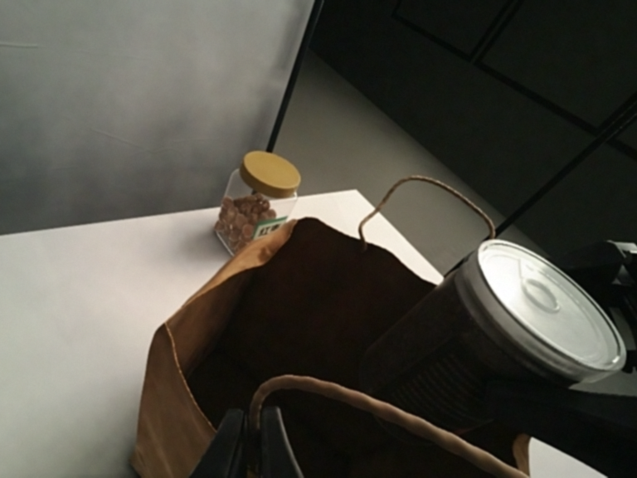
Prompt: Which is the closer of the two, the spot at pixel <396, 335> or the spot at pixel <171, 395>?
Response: spot at pixel <171, 395>

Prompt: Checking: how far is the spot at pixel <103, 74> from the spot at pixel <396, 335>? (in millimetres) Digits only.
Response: 681

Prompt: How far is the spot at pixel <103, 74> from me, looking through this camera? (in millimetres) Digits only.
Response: 565

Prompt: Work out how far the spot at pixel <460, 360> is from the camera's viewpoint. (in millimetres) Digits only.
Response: 172

